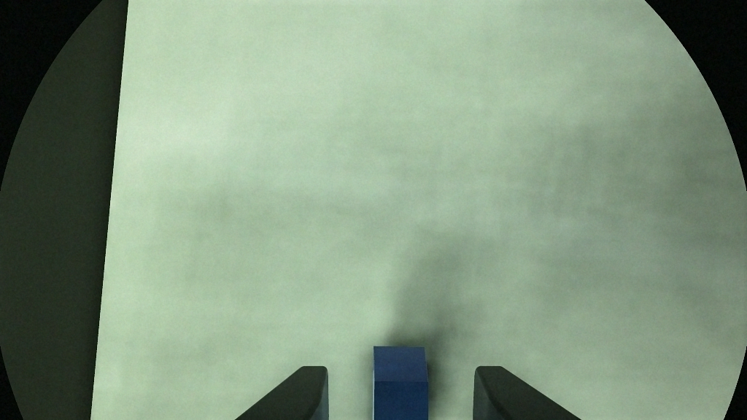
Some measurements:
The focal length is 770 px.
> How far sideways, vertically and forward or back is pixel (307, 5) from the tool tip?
18 mm left, 58 mm up and 62 mm forward to get there.
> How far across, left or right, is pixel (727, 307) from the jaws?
About 66 mm right, I think.
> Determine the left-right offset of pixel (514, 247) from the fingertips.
24 mm right to line up with pixel (514, 247).
